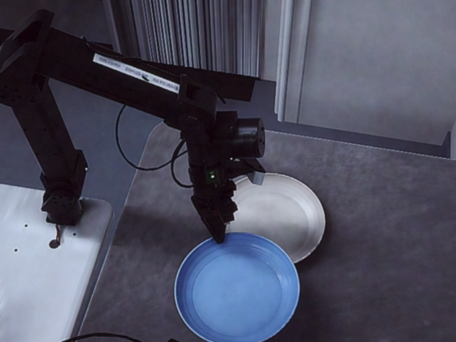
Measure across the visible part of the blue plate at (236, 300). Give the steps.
Physical size ≈ 20.0 cm
Edges: (174, 289), (299, 289)
Apparent size = 299 − 174 = 125 px
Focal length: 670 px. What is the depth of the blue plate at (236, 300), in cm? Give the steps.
Depth = focal length × physical size ÷ apparent size = 670 × 20.0 ÷ 125 = 107.2 cm
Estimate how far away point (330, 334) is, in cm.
111.5
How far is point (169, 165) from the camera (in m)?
1.297
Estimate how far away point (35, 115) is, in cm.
96.6
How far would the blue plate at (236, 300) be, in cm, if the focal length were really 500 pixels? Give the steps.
Depth = focal length × physical size ÷ apparent size = 500 × 20.0 ÷ 125 = 80.0 cm
